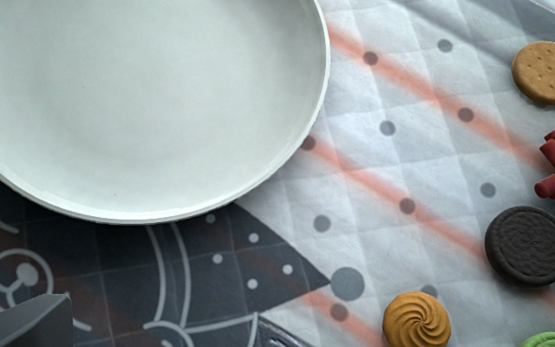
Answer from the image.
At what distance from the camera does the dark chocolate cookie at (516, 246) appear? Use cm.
33.7 cm
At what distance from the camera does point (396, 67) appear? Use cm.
38.6 cm
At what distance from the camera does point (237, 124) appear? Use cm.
35.7 cm
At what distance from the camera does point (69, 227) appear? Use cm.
33.5 cm
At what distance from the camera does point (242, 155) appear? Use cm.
34.6 cm
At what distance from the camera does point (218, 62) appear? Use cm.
37.1 cm
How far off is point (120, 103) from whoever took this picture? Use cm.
35.7 cm
